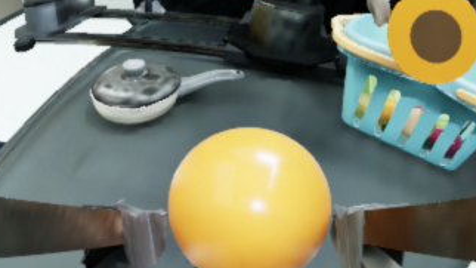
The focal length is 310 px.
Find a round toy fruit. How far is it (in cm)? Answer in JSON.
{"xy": [252, 179], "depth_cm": 8.3}
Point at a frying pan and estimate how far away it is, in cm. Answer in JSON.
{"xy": [189, 83], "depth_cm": 37.6}
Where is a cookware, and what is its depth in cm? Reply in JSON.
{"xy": [133, 86], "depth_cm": 32.7}
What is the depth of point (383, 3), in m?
0.152
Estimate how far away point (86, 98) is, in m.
0.371
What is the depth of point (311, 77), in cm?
50.5
